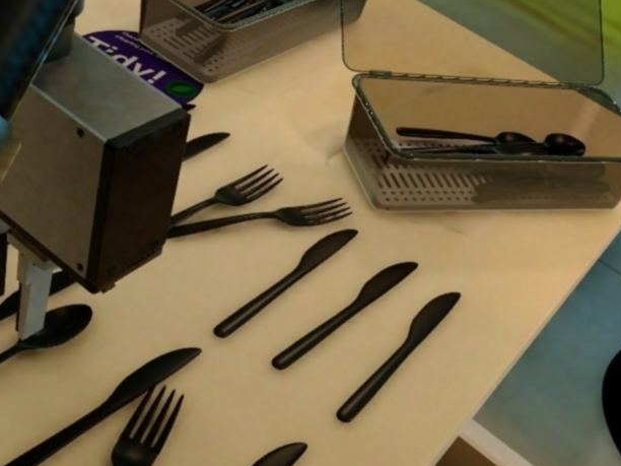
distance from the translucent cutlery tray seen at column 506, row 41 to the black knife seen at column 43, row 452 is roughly 52.3 centimeters
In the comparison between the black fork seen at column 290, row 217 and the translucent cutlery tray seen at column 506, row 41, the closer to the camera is the black fork.
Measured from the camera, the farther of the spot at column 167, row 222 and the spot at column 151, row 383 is the spot at column 151, row 383.
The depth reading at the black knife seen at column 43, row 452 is 50.0 centimeters.
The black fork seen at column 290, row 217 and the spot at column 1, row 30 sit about 43.7 centimeters from each other.
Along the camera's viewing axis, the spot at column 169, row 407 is 54.5 centimeters out.
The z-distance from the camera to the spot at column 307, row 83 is 84.5 centimeters.
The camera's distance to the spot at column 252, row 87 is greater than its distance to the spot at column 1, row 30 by 55.2 centimeters.
